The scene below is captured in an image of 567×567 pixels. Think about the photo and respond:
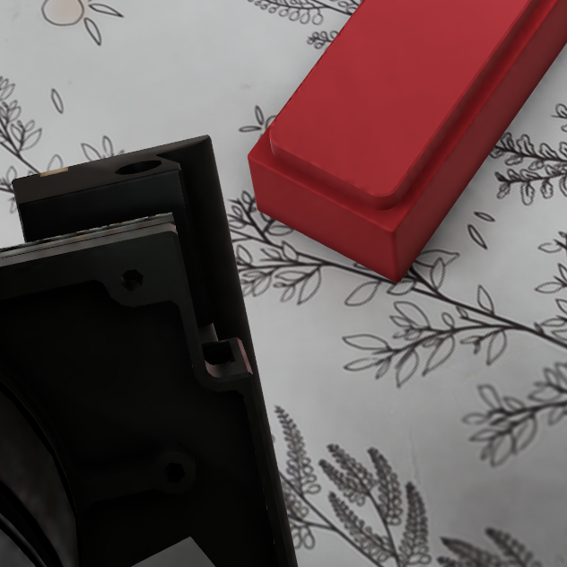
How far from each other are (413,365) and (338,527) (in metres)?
0.03

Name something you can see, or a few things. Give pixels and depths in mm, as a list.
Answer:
- long red toy brick [402, 151]: 459 mm

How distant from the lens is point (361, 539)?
0.45 metres

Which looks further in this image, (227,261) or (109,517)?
(227,261)

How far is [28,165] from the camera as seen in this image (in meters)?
0.49

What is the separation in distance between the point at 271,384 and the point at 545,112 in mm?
76

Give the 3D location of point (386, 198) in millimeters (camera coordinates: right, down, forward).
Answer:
(18, -15, 456)

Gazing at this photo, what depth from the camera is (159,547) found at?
29.6 cm

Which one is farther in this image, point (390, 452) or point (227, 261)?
point (390, 452)

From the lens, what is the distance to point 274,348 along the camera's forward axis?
470 mm

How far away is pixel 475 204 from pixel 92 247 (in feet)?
0.67

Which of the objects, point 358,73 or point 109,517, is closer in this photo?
point 109,517

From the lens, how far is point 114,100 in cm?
49.9

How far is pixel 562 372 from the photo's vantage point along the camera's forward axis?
46.3 centimetres

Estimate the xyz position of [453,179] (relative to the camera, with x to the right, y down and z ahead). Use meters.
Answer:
(0.031, -0.019, 0.474)

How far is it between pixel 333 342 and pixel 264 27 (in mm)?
71

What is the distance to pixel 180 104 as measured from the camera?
0.50 metres

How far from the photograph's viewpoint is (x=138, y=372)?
0.29 meters
